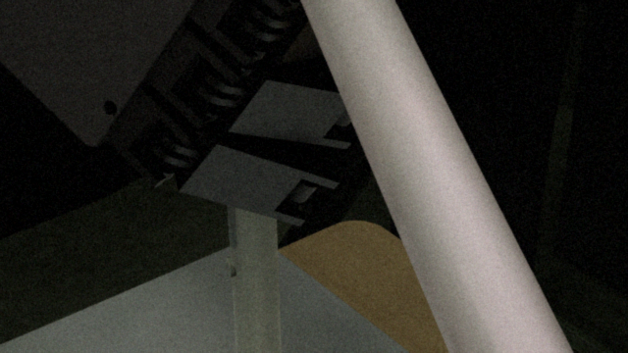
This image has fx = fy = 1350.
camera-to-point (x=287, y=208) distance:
19.5 in.
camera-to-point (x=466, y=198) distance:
11.9 in.
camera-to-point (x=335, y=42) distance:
13.9 in.
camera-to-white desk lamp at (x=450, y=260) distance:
11.5 in.
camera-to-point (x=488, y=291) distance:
11.2 in.
